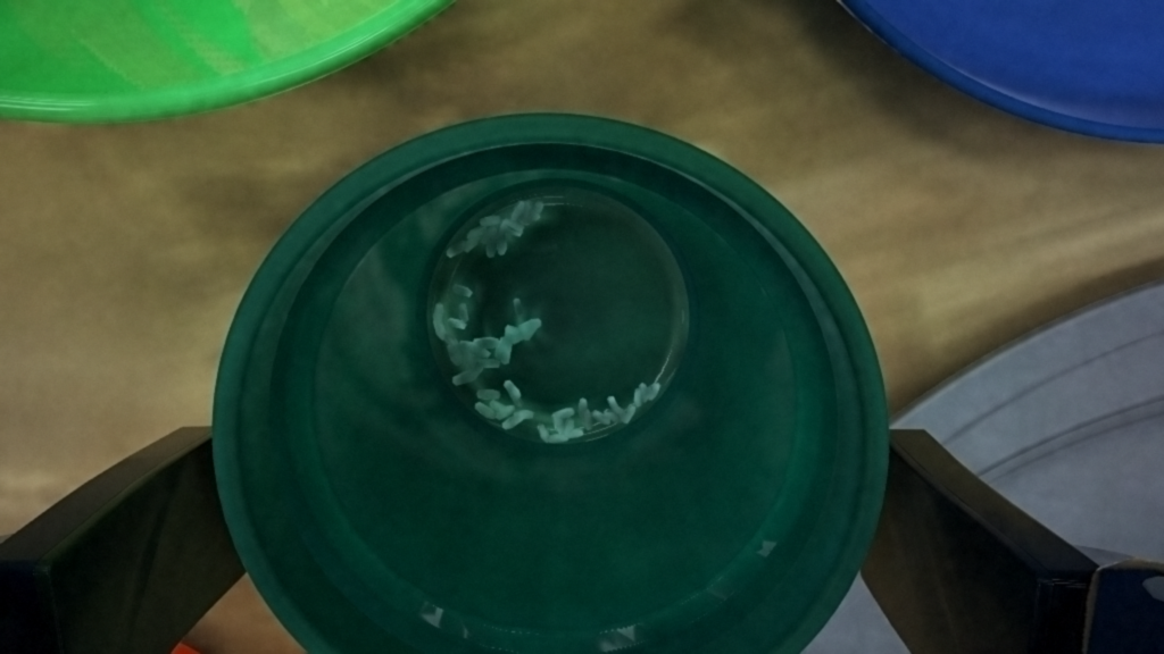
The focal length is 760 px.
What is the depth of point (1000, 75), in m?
0.149
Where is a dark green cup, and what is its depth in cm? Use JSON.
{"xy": [516, 294], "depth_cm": 16.0}
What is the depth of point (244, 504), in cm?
8.5
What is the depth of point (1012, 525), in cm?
7.2
